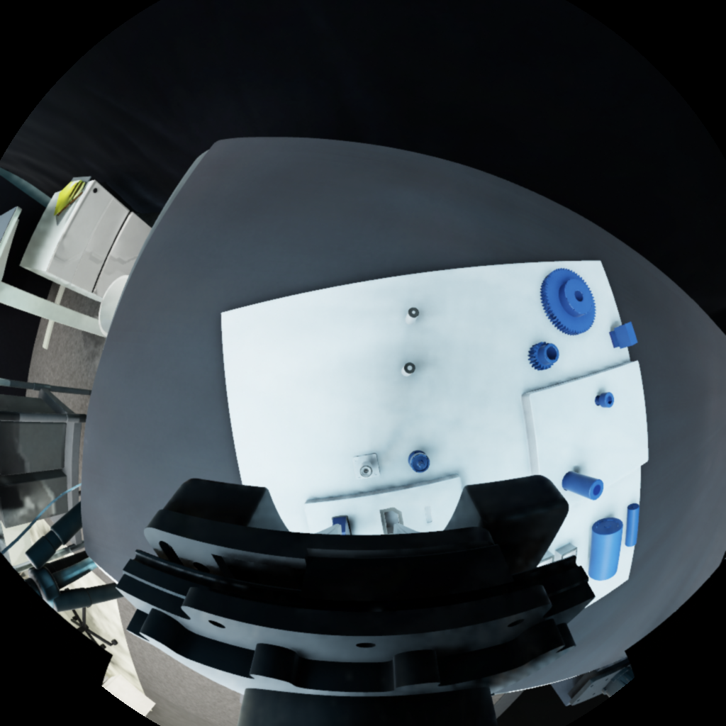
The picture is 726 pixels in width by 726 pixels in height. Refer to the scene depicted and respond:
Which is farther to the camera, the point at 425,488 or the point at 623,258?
the point at 623,258

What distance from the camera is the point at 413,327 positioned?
0.215 m

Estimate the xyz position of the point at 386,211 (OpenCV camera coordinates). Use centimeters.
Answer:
(2.1, -13.9, 23.8)

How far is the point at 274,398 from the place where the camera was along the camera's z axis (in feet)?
0.690

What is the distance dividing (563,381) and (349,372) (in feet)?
0.597

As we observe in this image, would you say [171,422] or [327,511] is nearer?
[327,511]

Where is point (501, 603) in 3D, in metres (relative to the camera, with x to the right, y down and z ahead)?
(0.017, 0.030, 0.024)

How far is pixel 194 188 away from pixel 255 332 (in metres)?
0.218

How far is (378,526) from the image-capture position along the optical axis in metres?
0.186

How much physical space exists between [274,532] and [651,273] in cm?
45.6

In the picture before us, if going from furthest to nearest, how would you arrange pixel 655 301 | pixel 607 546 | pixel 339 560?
pixel 655 301
pixel 607 546
pixel 339 560

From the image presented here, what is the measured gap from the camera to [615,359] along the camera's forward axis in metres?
0.205

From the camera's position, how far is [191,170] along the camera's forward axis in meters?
0.262

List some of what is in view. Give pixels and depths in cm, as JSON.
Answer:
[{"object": "cart", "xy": [66, 415], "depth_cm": 59.9}, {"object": "blue upright peg", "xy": [578, 482], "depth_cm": 16.0}, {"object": "large blue cylinder", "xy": [607, 532], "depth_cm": 15.8}, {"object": "small blue gear", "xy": [542, 354], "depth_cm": 19.1}, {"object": "large blue gear", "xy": [566, 300], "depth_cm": 19.5}]

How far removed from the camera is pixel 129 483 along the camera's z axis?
0.208m

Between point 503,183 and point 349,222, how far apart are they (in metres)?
0.177

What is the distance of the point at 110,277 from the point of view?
0.855m

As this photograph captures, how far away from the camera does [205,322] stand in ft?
0.747
